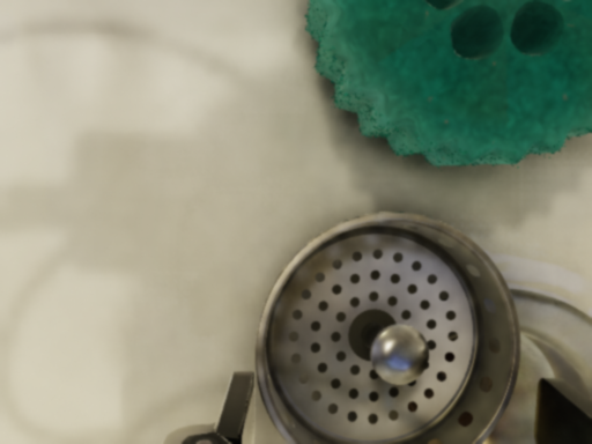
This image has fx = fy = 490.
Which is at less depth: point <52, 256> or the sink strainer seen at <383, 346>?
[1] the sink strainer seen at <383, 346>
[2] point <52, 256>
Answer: [1] the sink strainer seen at <383, 346>
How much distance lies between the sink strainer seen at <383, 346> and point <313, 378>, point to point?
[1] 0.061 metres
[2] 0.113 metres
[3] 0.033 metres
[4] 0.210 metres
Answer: [3] 0.033 metres
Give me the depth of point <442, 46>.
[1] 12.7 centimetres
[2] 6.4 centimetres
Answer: [1] 12.7 centimetres
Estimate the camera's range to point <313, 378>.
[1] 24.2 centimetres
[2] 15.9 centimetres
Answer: [2] 15.9 centimetres
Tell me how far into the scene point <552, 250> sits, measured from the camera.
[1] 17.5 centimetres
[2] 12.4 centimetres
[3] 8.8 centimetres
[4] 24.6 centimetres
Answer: [1] 17.5 centimetres
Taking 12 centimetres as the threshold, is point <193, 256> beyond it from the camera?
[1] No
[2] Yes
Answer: [2] Yes
